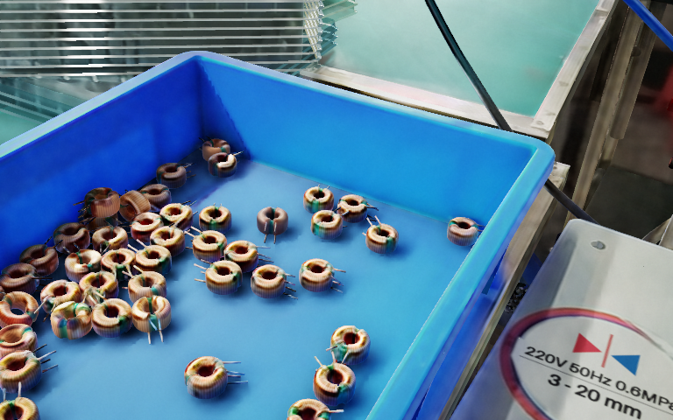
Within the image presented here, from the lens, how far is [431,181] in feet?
1.691

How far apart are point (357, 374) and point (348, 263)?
98 mm

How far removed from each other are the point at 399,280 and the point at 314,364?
9.3 centimetres

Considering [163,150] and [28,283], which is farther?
[163,150]

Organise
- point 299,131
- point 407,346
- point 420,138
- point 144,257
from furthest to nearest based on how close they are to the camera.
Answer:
point 299,131, point 420,138, point 144,257, point 407,346

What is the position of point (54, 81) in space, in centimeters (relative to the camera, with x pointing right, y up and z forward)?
(-24.2, 11.0, 62.5)

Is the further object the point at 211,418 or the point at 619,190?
the point at 619,190

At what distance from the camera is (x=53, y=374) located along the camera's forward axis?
380 mm

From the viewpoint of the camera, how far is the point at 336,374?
1.251 ft

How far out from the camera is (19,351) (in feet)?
1.232

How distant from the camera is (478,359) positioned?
1.539ft

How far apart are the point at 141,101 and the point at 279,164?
115 mm

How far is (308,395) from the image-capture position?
0.380 meters

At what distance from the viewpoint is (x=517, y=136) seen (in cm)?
48.3

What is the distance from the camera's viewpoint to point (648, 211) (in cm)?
165.1

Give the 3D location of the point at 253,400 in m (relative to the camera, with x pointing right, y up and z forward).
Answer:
(-0.043, -0.098, 0.375)

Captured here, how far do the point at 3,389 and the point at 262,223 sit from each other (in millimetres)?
192
